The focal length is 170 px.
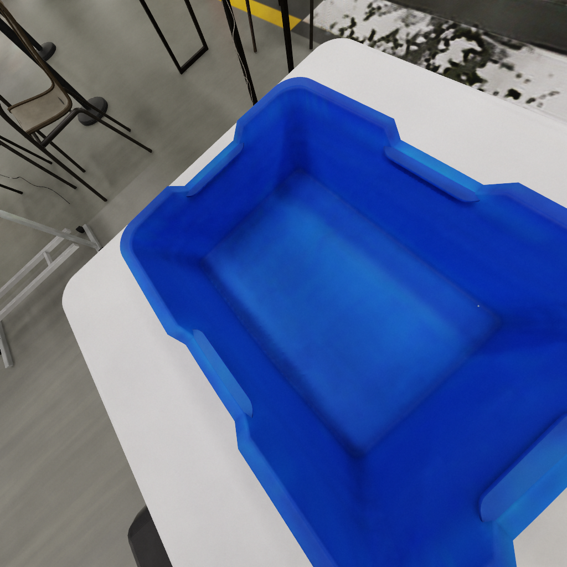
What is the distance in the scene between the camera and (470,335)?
15.9 cm

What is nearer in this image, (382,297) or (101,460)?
(382,297)

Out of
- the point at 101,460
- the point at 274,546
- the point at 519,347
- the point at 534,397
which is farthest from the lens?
the point at 101,460

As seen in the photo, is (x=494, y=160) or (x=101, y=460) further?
(x=101, y=460)

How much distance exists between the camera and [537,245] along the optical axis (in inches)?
4.39

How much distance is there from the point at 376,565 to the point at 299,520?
52 mm

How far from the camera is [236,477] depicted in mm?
172

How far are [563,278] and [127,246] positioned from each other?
1.059 feet

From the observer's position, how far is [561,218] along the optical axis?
10.0 centimetres

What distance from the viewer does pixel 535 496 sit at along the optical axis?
0.086 metres

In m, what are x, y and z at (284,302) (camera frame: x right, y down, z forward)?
(0.001, 0.022, 0.198)

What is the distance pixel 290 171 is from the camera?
0.226 meters

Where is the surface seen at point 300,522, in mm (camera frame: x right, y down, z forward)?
(9, 128, 94)

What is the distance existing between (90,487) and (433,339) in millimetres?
1790

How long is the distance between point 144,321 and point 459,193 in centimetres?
34.3

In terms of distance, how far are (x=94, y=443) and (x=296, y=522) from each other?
1627mm

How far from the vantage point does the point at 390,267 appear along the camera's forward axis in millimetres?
184

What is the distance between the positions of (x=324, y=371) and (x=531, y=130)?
34.0cm

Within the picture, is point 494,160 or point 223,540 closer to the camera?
point 223,540

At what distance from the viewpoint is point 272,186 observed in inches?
8.78

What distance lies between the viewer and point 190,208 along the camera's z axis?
0.588 ft

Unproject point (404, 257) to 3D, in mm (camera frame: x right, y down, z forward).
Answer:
(127, -28, 184)

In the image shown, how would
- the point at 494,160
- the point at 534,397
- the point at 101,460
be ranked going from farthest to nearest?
the point at 101,460, the point at 494,160, the point at 534,397
